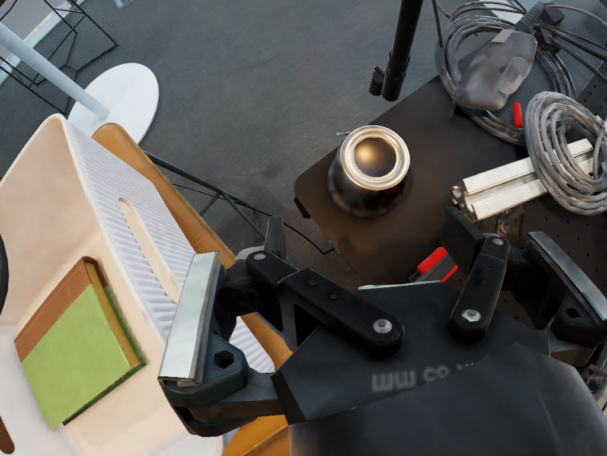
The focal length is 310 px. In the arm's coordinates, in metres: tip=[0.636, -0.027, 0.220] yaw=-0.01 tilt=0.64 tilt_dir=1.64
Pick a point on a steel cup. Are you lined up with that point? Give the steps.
Steel cup: pixel (382, 157)
Spot straight below the gripper: (349, 241)
Error right in the picture ≈ 0.027 m
Error up in the picture ≈ 0.057 m
Picture right, in the arm's axes = (cos(yaw), sin(yaw)) = (cos(-0.01), sin(-0.01)) = (1.000, -0.010)
Picture up, in the arm's axes = (-sin(yaw), cos(yaw)) = (0.010, 1.000)
Move = error right × picture right + error up × picture up = 0.027 × (1.000, -0.010) + 0.057 × (0.010, 1.000) = (0.028, 0.057) m
New position = tip + move = (0.636, -0.027) + (0.028, 0.057) = (0.664, 0.030) m
Distance to move = √(0.028² + 0.057²) = 0.064 m
Lined up (within 0.02 m)? 0.064 ≥ 0.02, so no
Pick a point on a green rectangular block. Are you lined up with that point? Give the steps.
Green rectangular block: pixel (84, 313)
Spot straight below the gripper: (349, 241)
Error right in the picture ≈ -0.298 m
Error up in the picture ≈ -0.071 m
Picture right, in the arm's axes = (cos(yaw), sin(yaw)) = (cos(-0.01), sin(-0.01)) = (1.000, -0.010)
Picture up, in the arm's axes = (-sin(yaw), cos(yaw)) = (0.010, 1.000)
Move = error right × picture right + error up × picture up = -0.298 × (1.000, -0.010) + (-0.071) × (0.010, 1.000) = (-0.299, -0.068) m
New position = tip + move = (0.636, -0.027) + (-0.299, -0.068) = (0.337, -0.095) m
Distance to move = √((-0.299)² + (-0.068)²) = 0.307 m
Lined up (within 0.02 m)? 0.307 ≥ 0.02, so no
